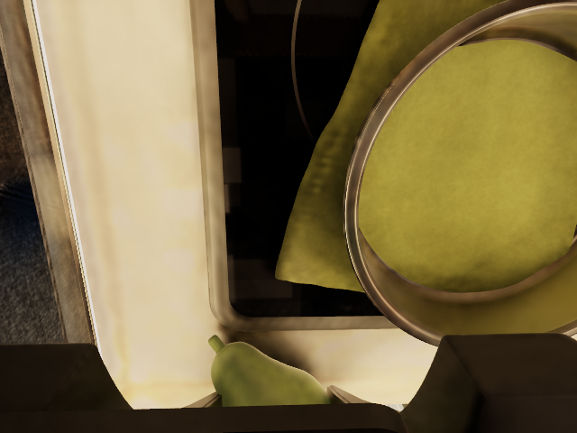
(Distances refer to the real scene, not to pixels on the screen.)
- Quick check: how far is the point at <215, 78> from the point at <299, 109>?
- Just about 0.027 m.
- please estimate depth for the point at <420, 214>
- About 0.124 m.
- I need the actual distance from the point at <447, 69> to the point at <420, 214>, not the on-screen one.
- roughly 0.045 m
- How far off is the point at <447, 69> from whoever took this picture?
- Roughly 0.108 m.
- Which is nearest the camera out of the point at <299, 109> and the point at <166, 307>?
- The point at <299, 109> sits closer.
